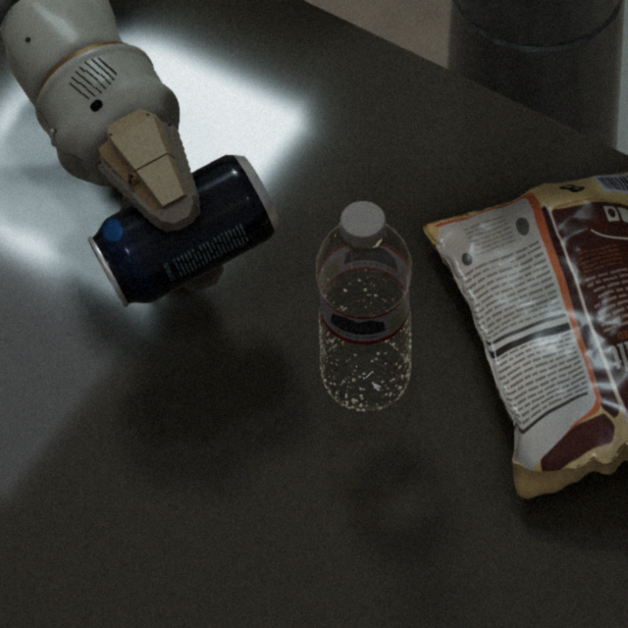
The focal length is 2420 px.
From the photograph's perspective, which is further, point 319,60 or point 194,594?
point 319,60

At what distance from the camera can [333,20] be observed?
6.236ft

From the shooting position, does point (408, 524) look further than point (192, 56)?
No

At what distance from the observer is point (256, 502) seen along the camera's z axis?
5.482ft

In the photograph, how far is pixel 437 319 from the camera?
1.748m

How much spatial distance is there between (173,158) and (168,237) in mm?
55

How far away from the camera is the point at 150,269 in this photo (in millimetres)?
1635

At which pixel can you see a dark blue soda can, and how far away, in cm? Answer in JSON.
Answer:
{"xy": [228, 208], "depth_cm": 163.8}

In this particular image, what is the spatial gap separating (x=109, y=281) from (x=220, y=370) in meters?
0.114

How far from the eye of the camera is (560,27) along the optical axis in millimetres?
2108

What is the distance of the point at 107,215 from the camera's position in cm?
180.5

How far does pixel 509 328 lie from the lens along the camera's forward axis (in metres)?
1.698

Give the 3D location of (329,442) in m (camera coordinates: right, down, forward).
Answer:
(0.011, 0.090, 1.695)

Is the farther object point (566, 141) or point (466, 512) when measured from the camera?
point (566, 141)

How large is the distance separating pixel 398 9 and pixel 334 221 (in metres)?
1.234

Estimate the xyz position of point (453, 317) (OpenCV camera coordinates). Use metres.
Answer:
(0.101, 0.002, 1.748)

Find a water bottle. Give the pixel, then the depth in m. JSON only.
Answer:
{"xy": [367, 376], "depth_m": 1.652}

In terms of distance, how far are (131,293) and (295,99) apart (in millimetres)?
283

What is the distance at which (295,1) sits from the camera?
6.273 feet
